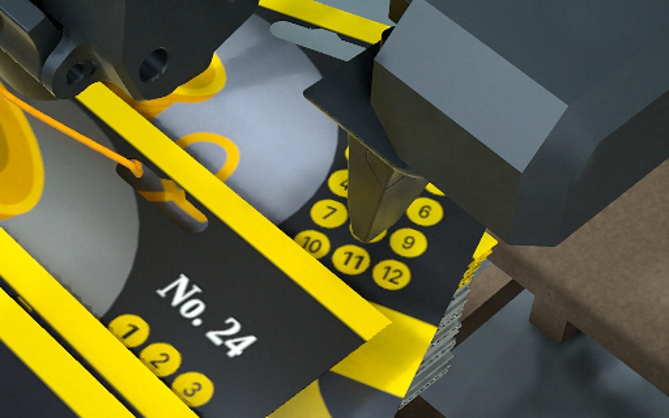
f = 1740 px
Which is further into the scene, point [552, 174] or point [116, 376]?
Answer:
Point [116, 376] lies farther out.
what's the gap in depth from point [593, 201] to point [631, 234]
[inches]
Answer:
It's 23.2 in deeper.
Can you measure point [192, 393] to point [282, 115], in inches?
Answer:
I get 3.6 in.
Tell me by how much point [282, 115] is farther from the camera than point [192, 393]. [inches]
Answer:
It's 2.7 in deeper.
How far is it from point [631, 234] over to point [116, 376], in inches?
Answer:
Around 22.5 in, point to point.
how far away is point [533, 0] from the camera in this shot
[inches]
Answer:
It's about 11.3 in away.
